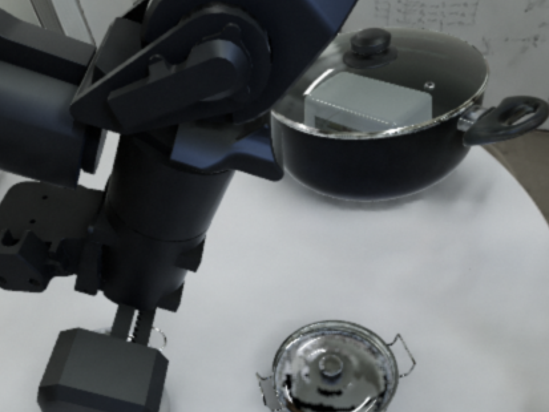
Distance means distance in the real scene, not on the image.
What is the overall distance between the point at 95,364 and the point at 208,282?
30.2 centimetres

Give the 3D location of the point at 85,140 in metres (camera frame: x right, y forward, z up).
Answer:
(-0.083, 0.214, 0.028)

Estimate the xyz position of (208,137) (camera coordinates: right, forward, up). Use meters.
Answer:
(-0.029, 0.215, 0.029)

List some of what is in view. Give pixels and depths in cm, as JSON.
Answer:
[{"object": "small steel pot", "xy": [311, 327], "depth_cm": 43.3}, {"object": "large black pot", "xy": [317, 169], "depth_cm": 57.7}, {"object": "domed steel lid", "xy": [344, 384], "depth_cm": 37.7}]

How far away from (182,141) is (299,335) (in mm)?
267

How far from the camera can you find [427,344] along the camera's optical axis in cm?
45.1

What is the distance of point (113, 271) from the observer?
26.1cm

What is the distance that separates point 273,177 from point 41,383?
152 mm

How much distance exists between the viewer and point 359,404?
366mm

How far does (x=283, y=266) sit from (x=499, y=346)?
21.8 centimetres

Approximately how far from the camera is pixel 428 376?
1.400ft

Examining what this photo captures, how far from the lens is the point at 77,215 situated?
26.4cm

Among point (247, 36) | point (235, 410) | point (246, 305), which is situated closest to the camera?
point (247, 36)

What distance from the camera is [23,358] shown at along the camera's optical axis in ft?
1.588

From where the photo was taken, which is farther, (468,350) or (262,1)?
(468,350)

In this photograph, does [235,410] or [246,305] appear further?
[246,305]

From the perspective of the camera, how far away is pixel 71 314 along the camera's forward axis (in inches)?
20.64

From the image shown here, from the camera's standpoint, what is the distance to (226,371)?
1.473 ft
